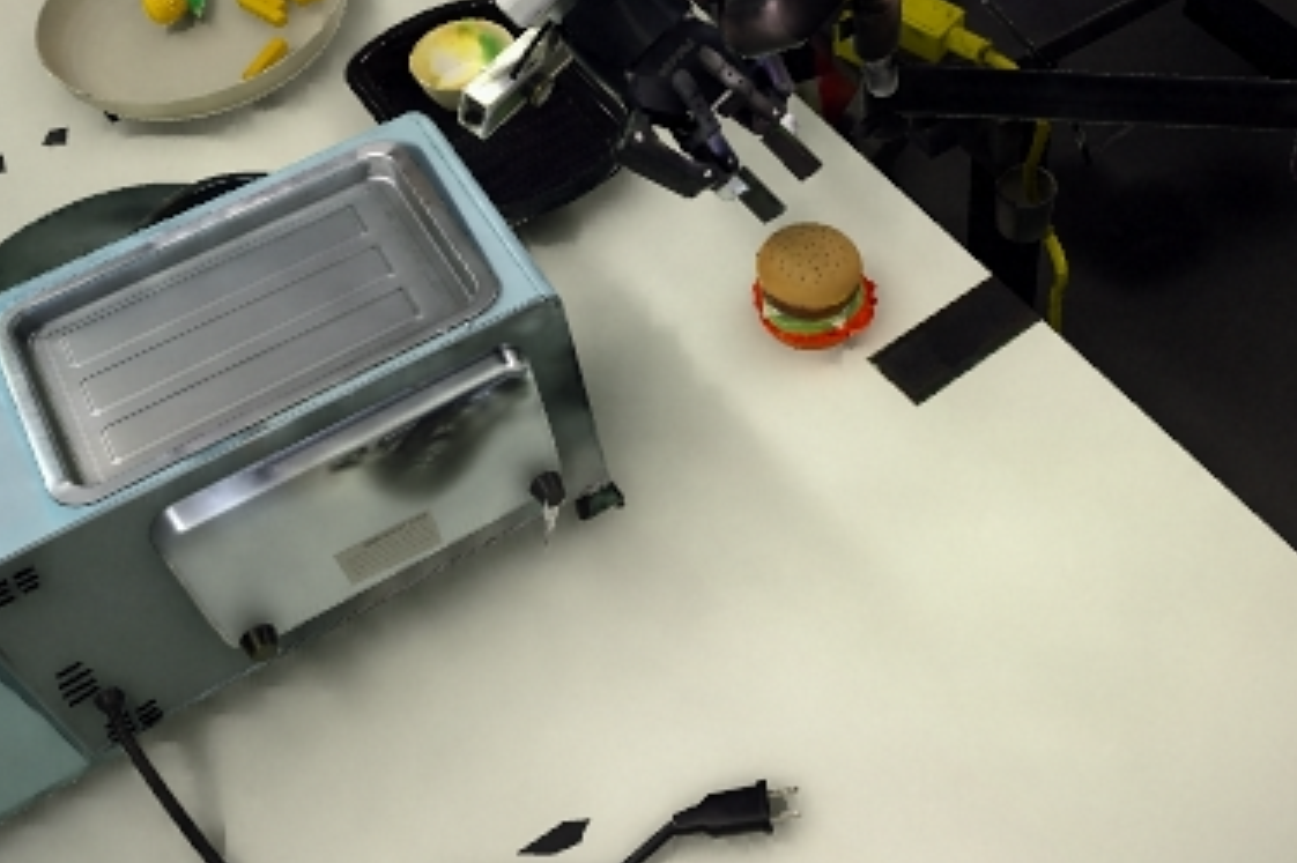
Give me the longest visible dimension of the metal baking tray located at (130, 362).
~9.1 inches

The beige plate located at (185, 67) — depth?
~48.1 inches

Estimate the camera's range to the power strip.
~43.3 inches

Which one is farther, camera-wise: the toy hamburger or the light blue toaster oven located at (192, 618)?
the toy hamburger

